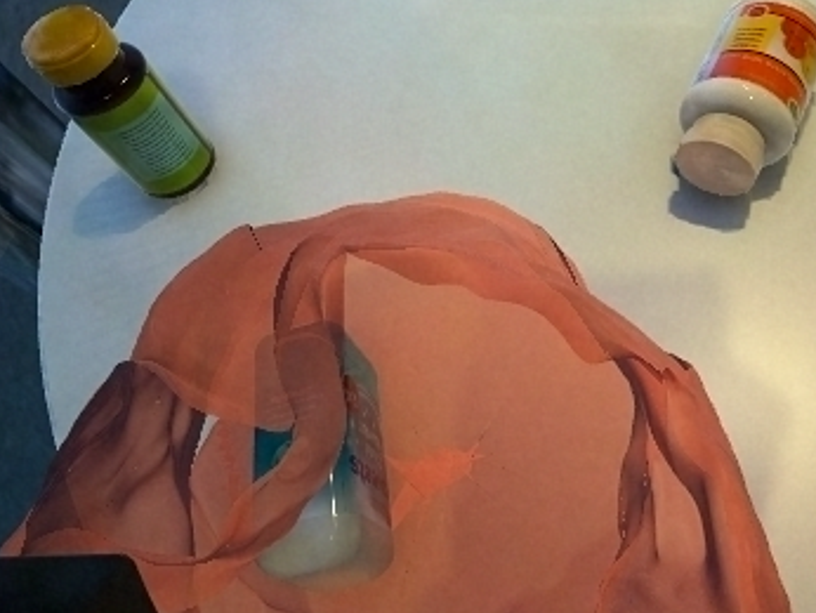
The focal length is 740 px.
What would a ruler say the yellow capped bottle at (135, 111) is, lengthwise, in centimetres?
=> 8.4 centimetres.
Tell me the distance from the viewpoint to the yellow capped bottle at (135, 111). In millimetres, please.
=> 385 millimetres.
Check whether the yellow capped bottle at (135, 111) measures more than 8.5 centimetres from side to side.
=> No.
